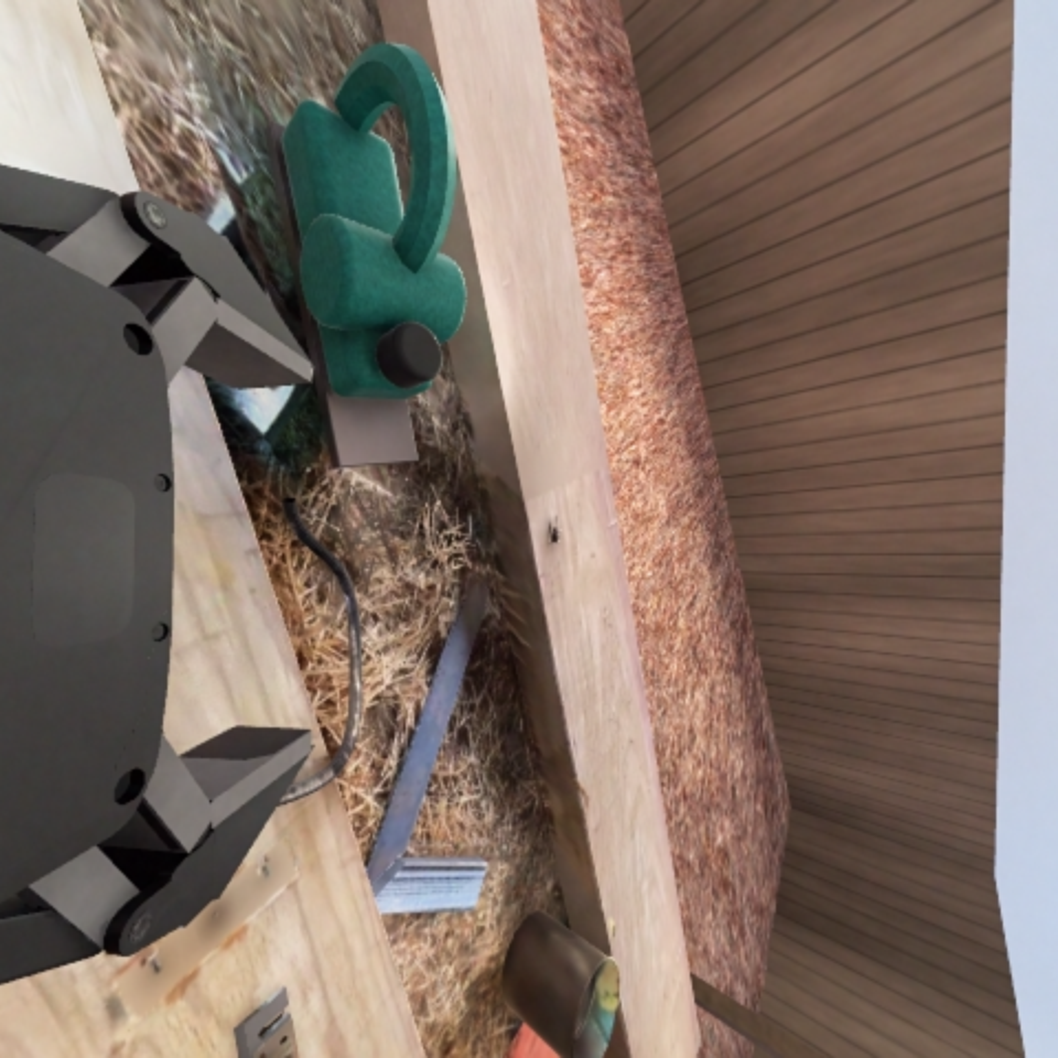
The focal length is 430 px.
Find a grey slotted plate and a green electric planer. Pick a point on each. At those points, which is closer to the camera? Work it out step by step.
Grey slotted plate: pixel (245, 1041), depth ≈ 24.1 cm
Green electric planer: pixel (362, 349), depth ≈ 31.9 cm
Comparison: 24.1 < 31.9
Closer: grey slotted plate
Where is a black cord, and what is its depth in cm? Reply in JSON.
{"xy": [296, 530], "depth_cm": 31.2}
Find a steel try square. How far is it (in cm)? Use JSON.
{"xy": [430, 889], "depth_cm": 39.8}
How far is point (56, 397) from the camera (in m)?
0.056
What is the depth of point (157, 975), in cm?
21.7
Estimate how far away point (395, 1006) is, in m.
0.313
